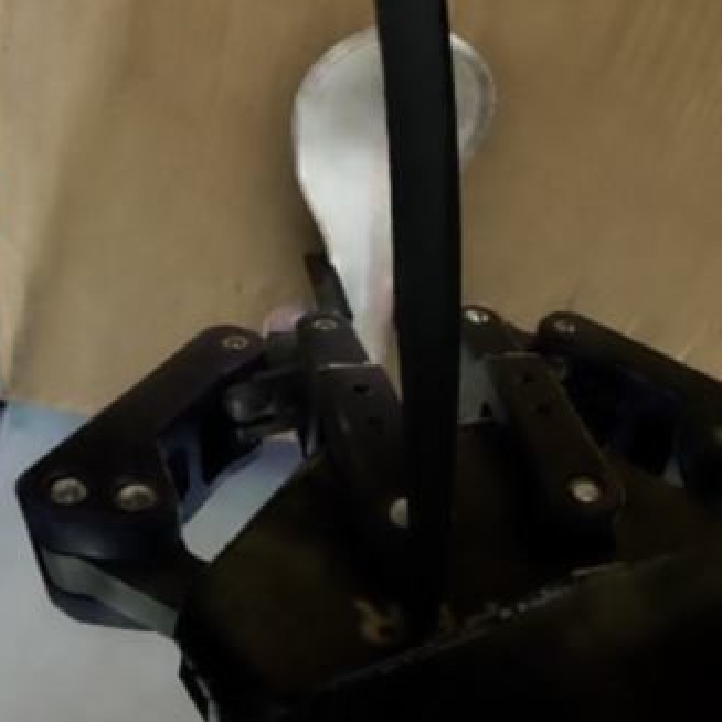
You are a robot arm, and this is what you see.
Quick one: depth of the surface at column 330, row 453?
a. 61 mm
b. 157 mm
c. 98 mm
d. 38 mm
c
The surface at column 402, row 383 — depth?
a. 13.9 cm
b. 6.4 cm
b
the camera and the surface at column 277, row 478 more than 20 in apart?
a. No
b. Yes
a
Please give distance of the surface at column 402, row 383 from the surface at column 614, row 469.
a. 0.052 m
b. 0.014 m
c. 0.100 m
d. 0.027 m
a
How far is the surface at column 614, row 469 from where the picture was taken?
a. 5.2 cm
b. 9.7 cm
b
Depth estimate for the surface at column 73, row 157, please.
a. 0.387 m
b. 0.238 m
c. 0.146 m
c
